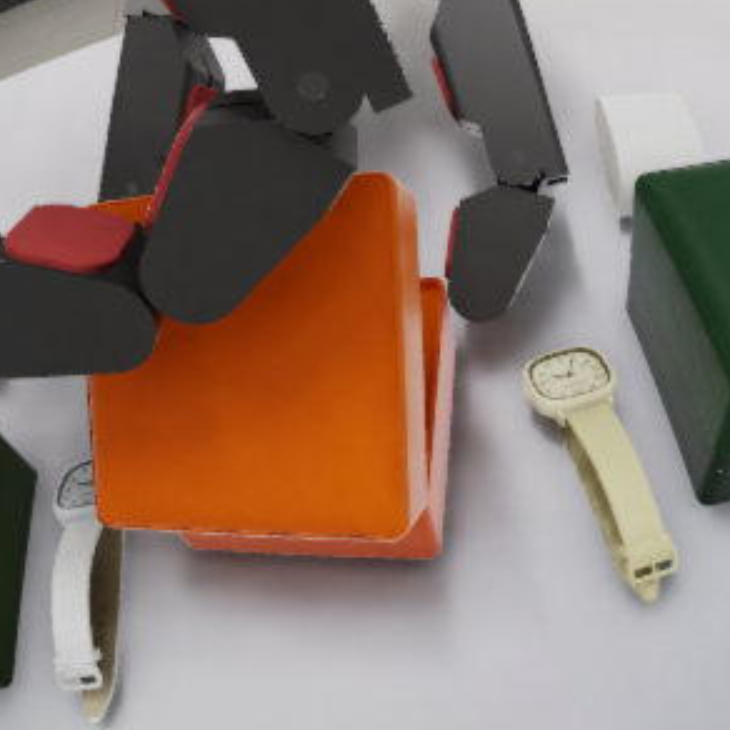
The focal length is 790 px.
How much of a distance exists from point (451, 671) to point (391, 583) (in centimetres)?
4.0

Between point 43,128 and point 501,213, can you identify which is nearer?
point 501,213

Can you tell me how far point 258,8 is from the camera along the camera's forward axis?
14.5 centimetres

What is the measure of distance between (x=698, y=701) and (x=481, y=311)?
16.3 cm

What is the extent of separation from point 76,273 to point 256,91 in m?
0.063

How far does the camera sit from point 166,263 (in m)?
0.175

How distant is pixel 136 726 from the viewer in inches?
10.23

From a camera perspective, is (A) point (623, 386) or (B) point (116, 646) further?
(A) point (623, 386)

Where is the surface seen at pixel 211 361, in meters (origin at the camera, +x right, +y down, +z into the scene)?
(-0.043, -0.001, 0.220)

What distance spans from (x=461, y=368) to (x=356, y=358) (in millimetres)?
127

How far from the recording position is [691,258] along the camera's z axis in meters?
0.245

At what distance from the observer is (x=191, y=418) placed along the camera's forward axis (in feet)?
0.730

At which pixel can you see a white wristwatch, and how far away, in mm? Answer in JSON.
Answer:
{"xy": [103, 561], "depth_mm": 302}

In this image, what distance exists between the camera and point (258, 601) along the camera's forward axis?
11.17 inches

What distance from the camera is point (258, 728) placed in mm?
253

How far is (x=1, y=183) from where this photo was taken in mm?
503

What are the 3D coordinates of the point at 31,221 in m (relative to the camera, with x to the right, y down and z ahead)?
(-0.086, -0.037, 0.189)

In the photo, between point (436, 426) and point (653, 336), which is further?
point (653, 336)

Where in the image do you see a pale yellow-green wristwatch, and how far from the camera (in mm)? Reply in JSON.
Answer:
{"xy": [563, 393], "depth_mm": 286}
